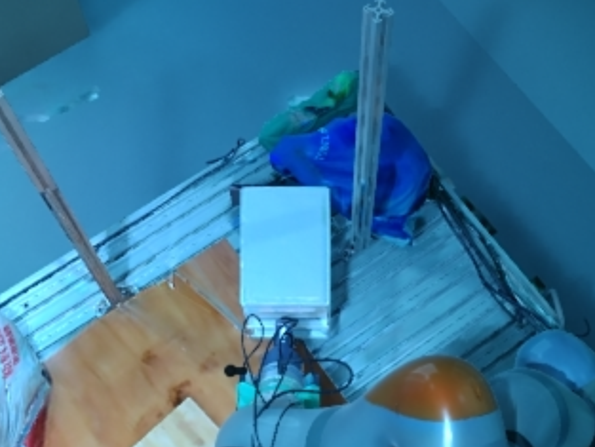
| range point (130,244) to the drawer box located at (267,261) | 0.37 m |
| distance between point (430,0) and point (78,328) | 1.75 m |
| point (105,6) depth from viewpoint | 3.15 m |
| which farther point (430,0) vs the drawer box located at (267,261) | Point (430,0) |
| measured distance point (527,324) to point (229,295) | 0.61 m |
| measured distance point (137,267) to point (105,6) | 1.44 m |
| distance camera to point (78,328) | 1.94 m |
